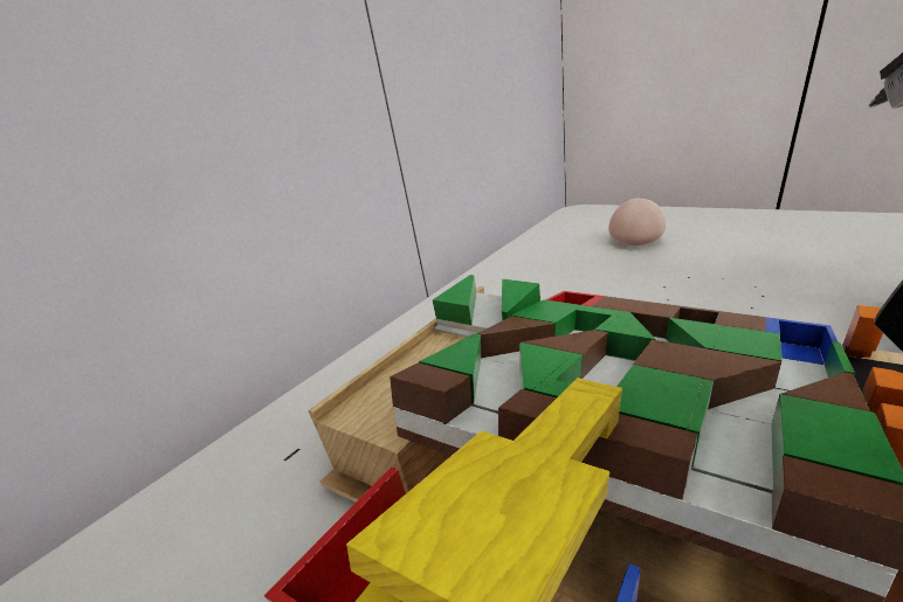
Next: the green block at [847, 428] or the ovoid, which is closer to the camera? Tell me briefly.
Closer: the green block

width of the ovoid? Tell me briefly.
Approximately 6.6 centimeters.

